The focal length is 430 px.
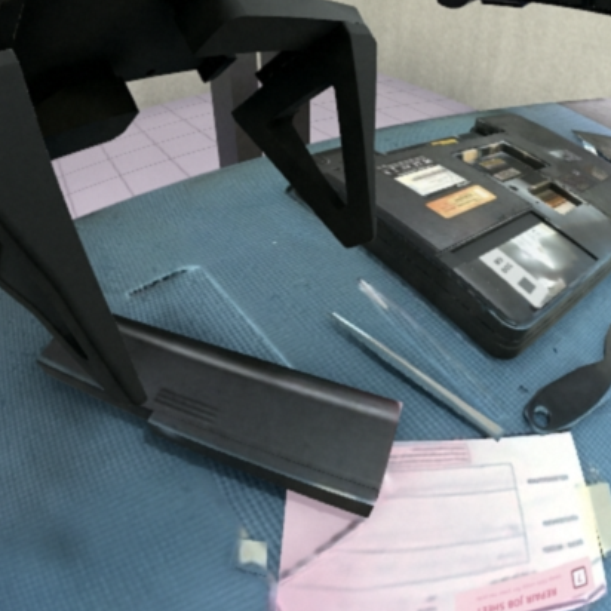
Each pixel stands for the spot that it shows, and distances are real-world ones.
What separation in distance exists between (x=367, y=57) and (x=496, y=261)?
0.190 m

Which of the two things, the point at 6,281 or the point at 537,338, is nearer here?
the point at 6,281

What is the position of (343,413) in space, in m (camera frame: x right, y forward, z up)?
(0.019, 0.203, -0.051)

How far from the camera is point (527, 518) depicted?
0.176 m

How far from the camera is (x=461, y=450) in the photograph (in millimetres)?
205

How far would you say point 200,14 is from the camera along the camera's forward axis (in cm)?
9.3

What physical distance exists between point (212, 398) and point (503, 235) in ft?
0.783

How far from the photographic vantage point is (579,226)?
315 millimetres

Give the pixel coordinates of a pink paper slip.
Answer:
[479,515]

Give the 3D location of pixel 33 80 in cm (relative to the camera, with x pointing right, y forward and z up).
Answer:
(-7.9, 9.8, 6.8)

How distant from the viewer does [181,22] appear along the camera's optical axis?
9.8cm

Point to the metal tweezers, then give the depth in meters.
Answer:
(413, 371), 0.237 meters

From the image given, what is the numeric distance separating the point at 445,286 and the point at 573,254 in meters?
0.123

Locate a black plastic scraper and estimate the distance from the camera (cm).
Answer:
[582,392], 22.7 cm

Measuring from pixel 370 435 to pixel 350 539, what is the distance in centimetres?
4.9

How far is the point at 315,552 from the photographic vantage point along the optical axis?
0.168 m

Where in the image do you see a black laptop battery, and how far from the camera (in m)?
[236, 411], 0.202 m

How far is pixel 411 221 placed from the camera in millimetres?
299

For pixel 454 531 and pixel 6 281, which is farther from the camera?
pixel 454 531

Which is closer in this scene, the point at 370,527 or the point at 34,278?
the point at 34,278

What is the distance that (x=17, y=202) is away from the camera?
0.196 feet
